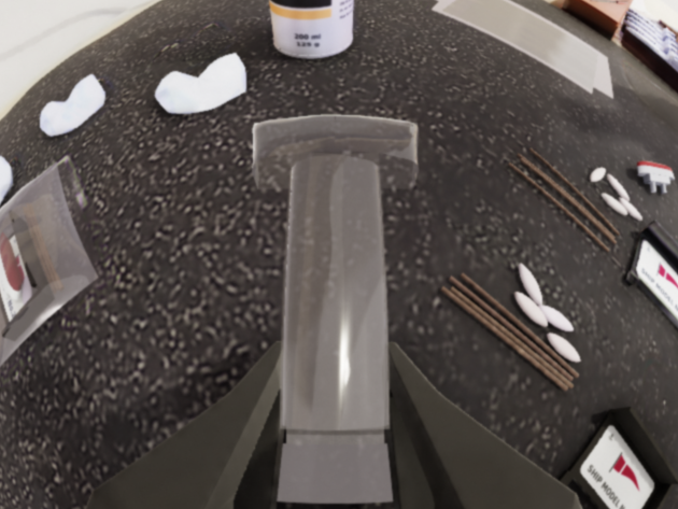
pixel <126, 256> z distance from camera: 14.2 cm
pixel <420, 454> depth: 6.2 cm
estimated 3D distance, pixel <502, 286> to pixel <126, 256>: 16.8 cm
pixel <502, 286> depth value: 14.0 cm
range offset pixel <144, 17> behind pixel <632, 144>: 5.8 cm
